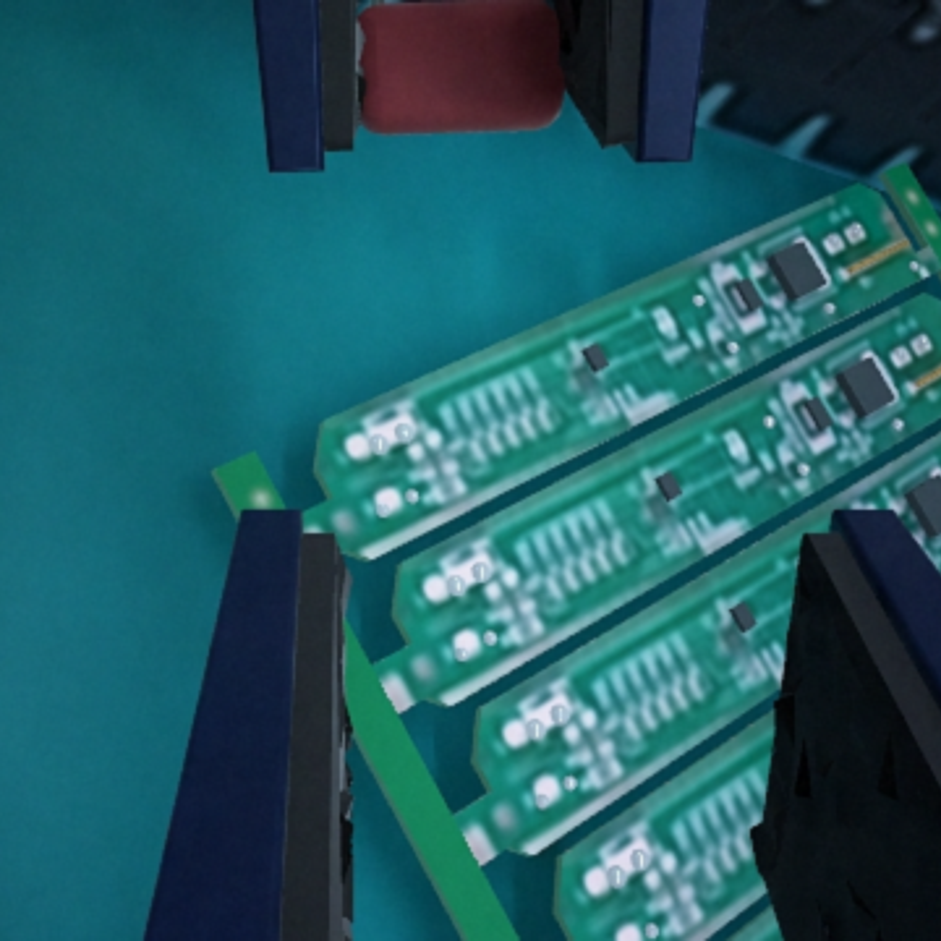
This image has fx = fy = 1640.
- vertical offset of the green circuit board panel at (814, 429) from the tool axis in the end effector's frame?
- In the end effector's frame, the vertical correction needed to align with the green circuit board panel at (814, 429) is 2.5 cm down.
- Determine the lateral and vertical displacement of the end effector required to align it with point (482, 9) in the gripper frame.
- Aligning the claw with point (482, 9) in gripper coordinates takes 0.3 cm left and 3.5 cm up.
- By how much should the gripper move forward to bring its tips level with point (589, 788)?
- Looking down the gripper's axis, the fingertips are behind point (589, 788) by 5.2 cm.
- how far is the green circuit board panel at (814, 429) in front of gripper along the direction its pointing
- The approach depth from the fingertips to the green circuit board panel at (814, 429) is about 9.5 cm.
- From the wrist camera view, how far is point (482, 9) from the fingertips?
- Point (482, 9) is located 5.5 cm from the end effector's fingertips.
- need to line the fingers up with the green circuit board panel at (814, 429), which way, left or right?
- The green circuit board panel at (814, 429) lies to the gripper's right.
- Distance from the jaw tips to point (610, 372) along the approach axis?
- Counting only the direction the gripper points, point (610, 372) is ahead of the jaw tips by 8.9 cm.
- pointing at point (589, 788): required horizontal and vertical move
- In the plane perpendicular to the gripper's axis, the tool must move to align with point (589, 788) by 1.2 cm right and 4.6 cm down.
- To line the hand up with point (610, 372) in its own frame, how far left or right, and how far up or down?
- Aligning the claw with point (610, 372) in the end effector's frame takes 1.7 cm right and 1.5 cm down.
